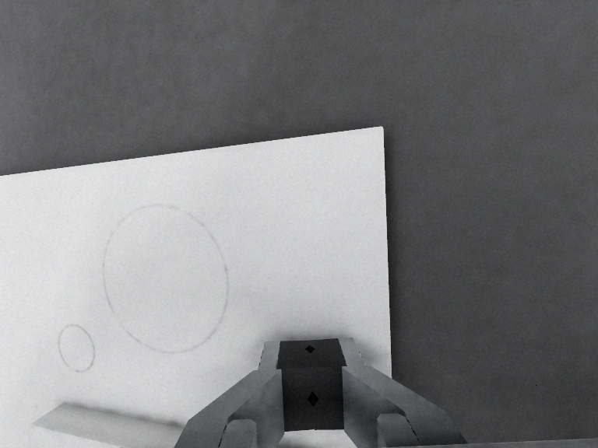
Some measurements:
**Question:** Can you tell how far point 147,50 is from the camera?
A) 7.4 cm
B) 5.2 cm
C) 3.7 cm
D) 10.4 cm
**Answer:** D) 10.4 cm

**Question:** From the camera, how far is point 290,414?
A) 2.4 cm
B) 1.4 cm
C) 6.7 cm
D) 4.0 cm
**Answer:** C) 6.7 cm

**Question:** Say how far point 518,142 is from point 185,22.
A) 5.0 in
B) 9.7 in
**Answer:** A) 5.0 in

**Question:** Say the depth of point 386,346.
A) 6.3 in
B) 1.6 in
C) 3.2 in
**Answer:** C) 3.2 in

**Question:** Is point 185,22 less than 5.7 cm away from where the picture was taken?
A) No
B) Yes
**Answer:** A) No

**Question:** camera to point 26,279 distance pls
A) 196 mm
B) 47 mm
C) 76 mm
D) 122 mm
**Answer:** D) 122 mm

